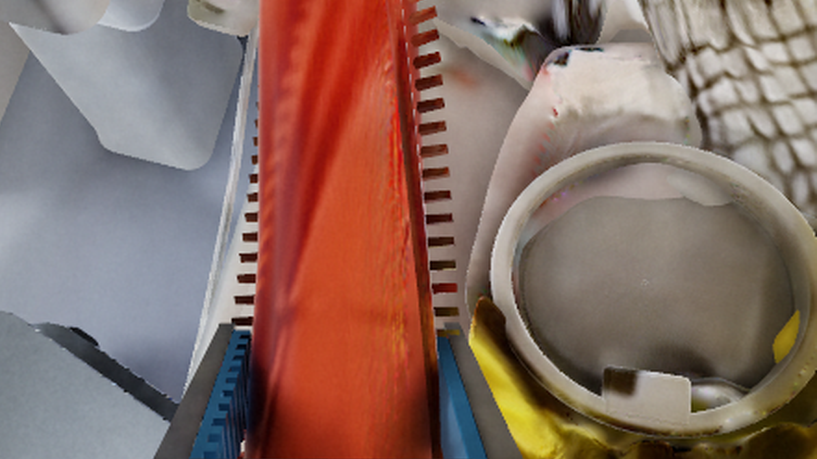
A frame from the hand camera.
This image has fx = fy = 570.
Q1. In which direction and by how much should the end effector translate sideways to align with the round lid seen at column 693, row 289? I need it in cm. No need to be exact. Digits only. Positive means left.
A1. -11

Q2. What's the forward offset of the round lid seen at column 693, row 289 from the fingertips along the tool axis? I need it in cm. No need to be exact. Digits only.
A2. 5

